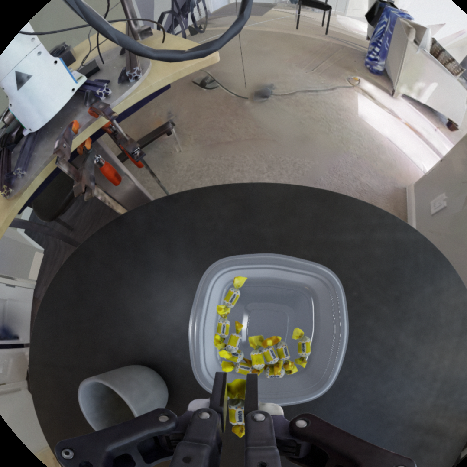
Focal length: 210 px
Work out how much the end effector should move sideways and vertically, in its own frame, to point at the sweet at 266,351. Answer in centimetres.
right: 2.6 cm, down: 4.2 cm
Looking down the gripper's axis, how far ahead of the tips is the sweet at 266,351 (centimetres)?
around 12.3 cm
